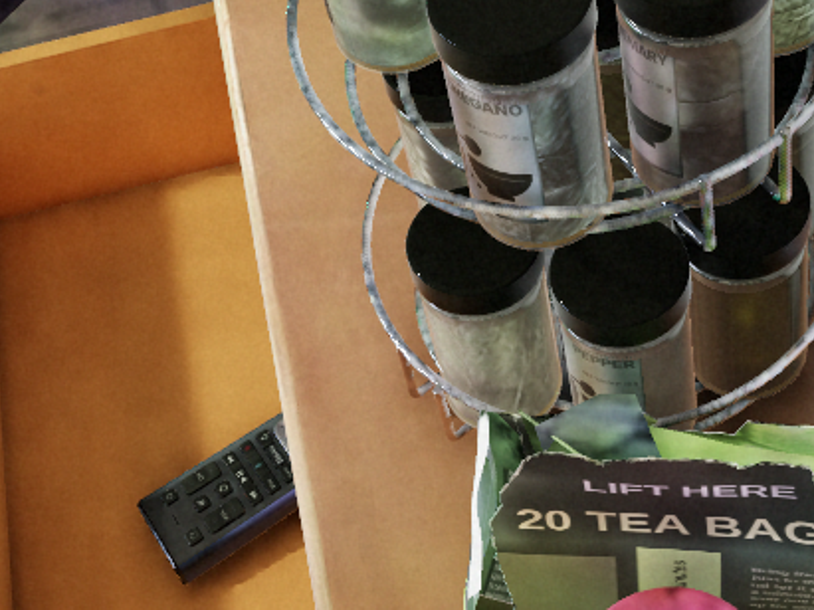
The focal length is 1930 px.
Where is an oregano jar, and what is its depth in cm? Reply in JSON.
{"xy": [531, 82], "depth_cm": 50.8}
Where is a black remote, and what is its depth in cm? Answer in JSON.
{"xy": [212, 506], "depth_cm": 96.1}
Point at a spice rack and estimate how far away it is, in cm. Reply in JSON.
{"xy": [640, 201], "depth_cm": 54.2}
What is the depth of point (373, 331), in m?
0.740
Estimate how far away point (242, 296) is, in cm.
106.7
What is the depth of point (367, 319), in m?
0.744
